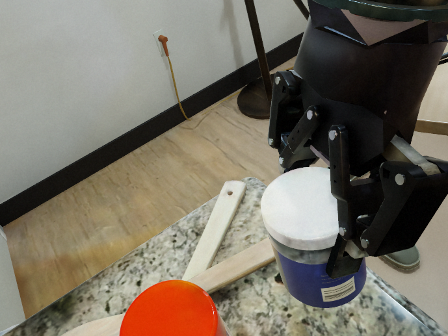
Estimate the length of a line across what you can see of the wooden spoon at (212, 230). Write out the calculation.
True size ≈ 2.4 cm
Edges: (205, 227), (225, 236)
Size in the image = √((225 − 205)² + (236 − 227)²) = 22 px
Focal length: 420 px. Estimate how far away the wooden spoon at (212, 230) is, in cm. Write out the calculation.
Distance from the camera = focal length × true size ÷ size in the image = 420 × 2.4 ÷ 22 = 45.8 cm
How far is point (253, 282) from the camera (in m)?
0.398
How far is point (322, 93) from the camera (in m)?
0.217
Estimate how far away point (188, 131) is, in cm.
214.5
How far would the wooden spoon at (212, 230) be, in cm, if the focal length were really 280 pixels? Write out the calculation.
Distance from the camera = focal length × true size ÷ size in the image = 280 × 2.4 ÷ 22 = 30.5 cm
